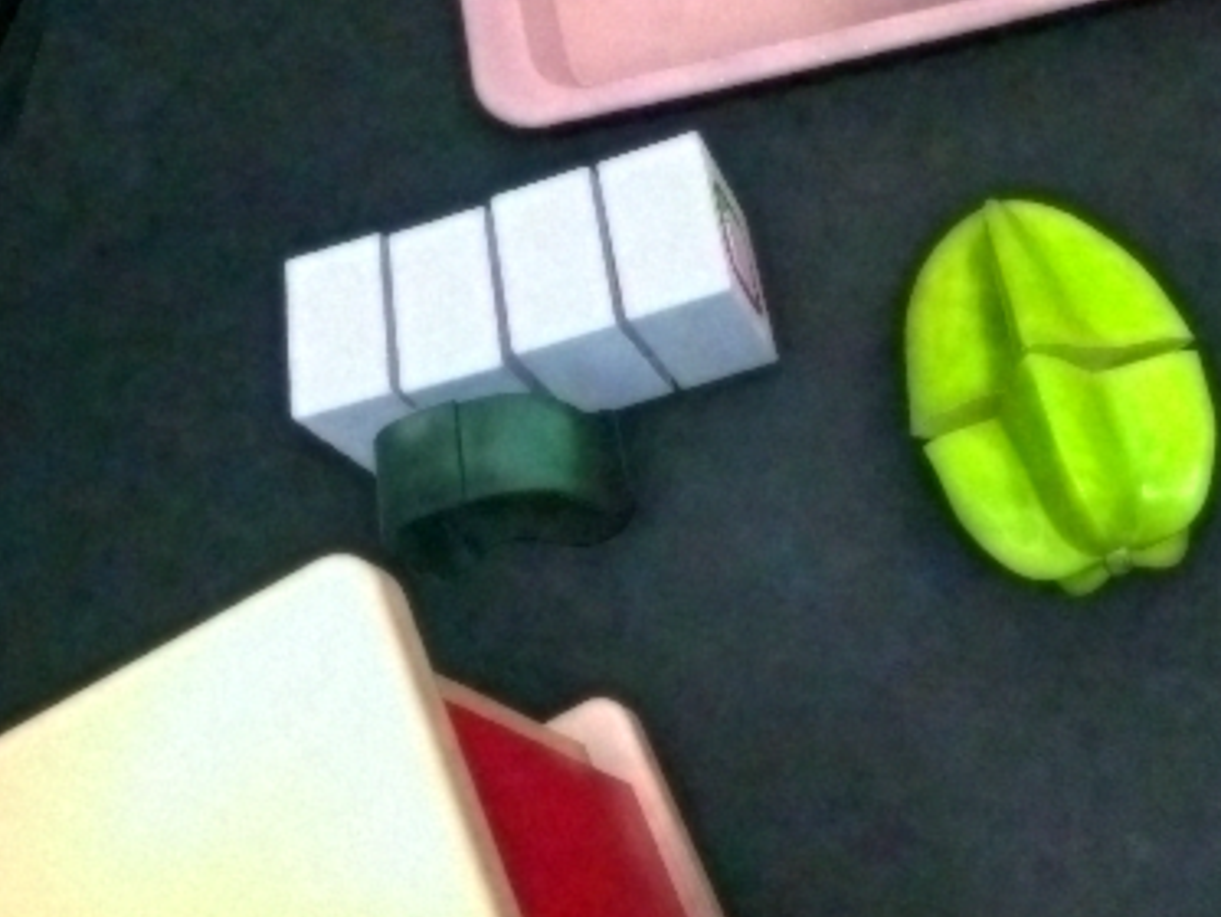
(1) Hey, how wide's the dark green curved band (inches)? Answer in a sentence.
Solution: It's about 1.9 inches across.
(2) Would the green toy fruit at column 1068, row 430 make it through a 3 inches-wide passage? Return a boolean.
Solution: true
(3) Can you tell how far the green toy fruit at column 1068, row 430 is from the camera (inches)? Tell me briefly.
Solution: About 9.7 inches from the camera.
